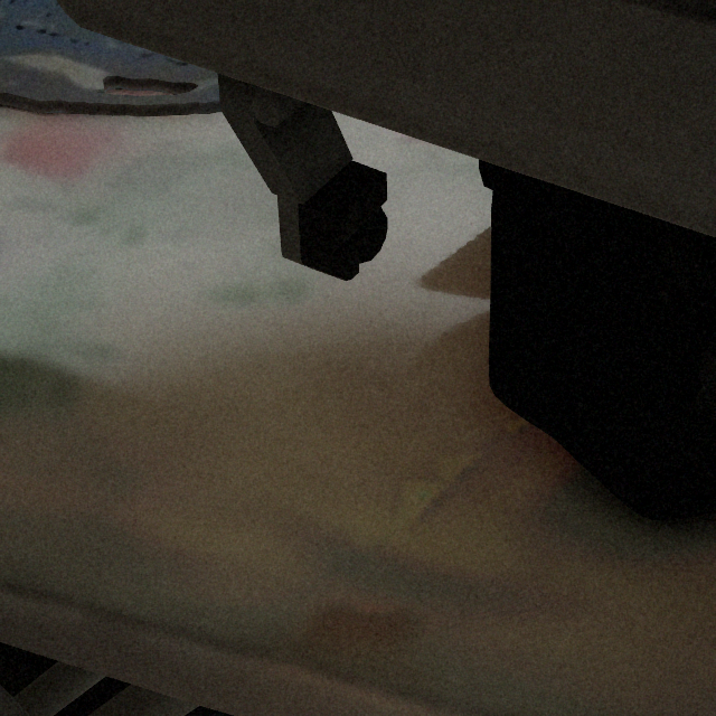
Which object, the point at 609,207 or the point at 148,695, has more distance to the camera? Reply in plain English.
Probably the point at 148,695.
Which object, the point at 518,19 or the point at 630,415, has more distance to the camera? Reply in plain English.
Probably the point at 630,415.
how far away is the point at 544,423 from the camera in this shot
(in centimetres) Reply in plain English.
I'd estimate 35.0 cm.
